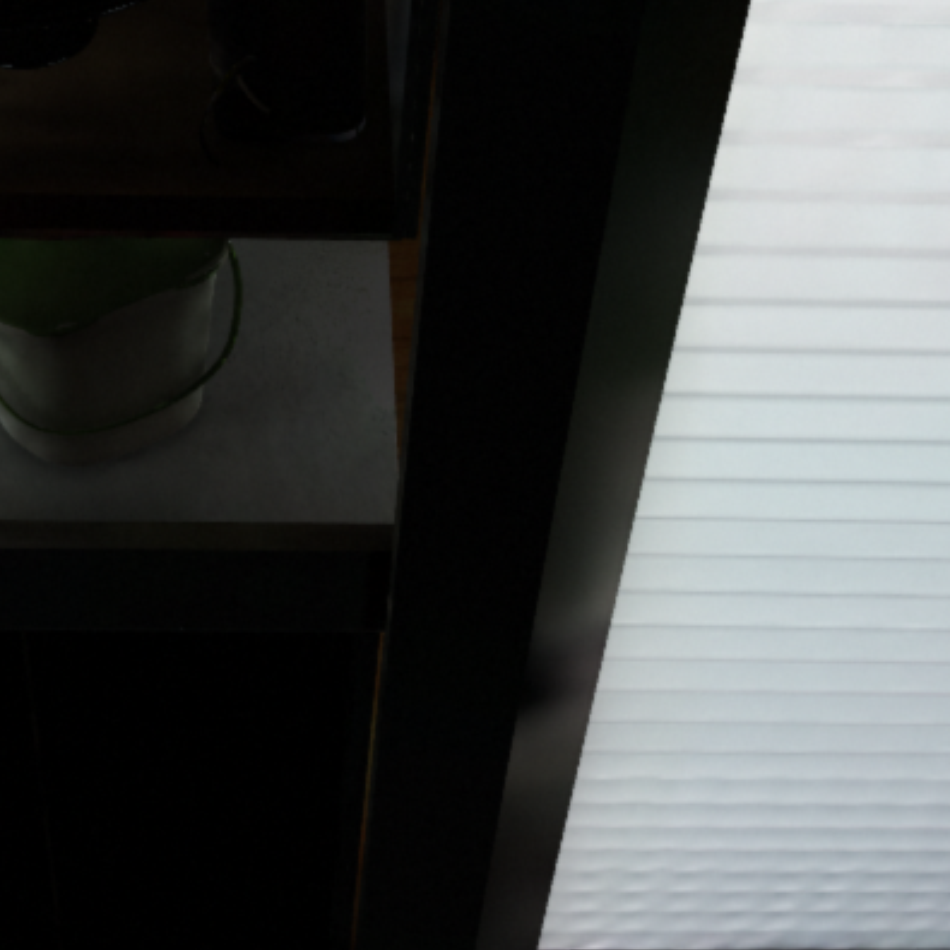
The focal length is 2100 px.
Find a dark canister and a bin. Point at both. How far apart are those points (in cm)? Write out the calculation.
Dark canister: pixel (277, 1), depth ≈ 153.4 cm
Bin: pixel (121, 373), depth ≈ 198.3 cm
Offset across the image ≈ 34.3 cm
Depth offset = 198.3 - 153.4 = 44.9 cm
Total distance = √(offset across the image² + depth offset²) = √(34.3² + 44.9²) = 56.5 cm
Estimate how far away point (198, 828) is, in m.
2.304
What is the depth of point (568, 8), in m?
1.290
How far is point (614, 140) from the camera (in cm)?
137.0
